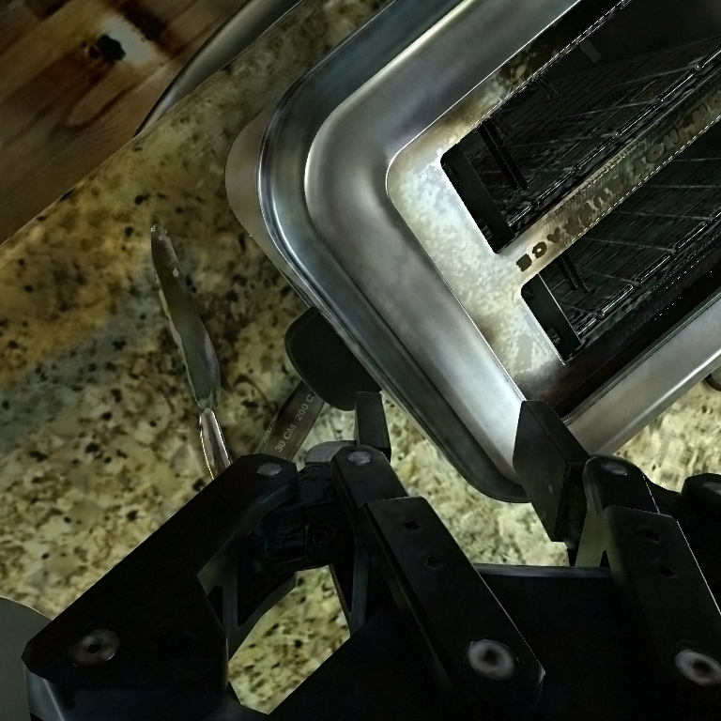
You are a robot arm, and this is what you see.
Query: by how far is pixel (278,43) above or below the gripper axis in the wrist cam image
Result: 13.5 centimeters up
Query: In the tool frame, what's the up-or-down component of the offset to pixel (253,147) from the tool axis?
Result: 7.7 centimeters up
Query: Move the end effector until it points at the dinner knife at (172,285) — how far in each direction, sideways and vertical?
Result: 13.6 centimeters left, 0.0 centimeters up
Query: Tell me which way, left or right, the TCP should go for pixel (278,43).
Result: left
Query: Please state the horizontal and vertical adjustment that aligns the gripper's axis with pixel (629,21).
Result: 11.0 centimeters right, 13.7 centimeters up
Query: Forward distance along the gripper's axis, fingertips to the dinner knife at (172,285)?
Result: 19.7 centimeters
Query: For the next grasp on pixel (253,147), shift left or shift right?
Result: left
